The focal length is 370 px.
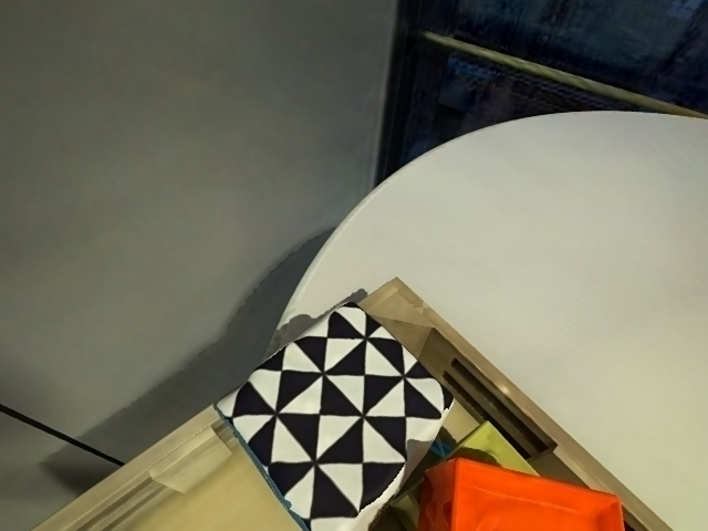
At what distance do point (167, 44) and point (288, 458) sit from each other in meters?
0.444

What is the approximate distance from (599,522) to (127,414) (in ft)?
2.371

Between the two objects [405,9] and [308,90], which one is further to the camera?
[405,9]

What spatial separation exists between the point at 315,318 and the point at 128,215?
1.066ft

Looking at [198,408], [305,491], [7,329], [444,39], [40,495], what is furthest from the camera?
[444,39]

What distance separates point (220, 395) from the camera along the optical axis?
36.19 inches

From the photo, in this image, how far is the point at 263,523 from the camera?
0.200 meters

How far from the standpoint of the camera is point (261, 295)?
860 mm

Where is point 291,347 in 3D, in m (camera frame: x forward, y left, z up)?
(0.175, 0.029, -0.039)

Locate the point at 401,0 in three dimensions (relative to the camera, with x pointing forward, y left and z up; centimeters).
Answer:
(77.9, -9.8, 55.1)

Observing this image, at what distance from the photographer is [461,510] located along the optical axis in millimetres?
118

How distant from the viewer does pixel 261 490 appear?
209 mm

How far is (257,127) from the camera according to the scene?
1.926ft

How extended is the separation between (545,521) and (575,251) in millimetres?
278

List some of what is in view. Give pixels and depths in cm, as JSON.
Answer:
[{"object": "patterned cube", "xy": [316, 436], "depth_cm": 15.3}]

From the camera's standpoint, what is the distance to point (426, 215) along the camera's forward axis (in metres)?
0.358

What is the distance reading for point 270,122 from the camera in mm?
608

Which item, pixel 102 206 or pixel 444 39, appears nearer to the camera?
pixel 102 206
